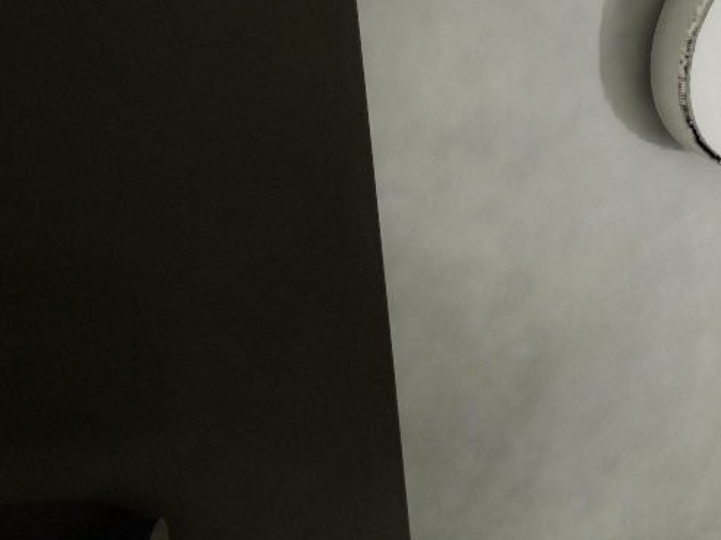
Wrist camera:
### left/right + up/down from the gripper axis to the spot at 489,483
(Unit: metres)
left 0.012, down 0.101

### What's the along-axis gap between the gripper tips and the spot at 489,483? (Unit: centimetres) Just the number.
12.8

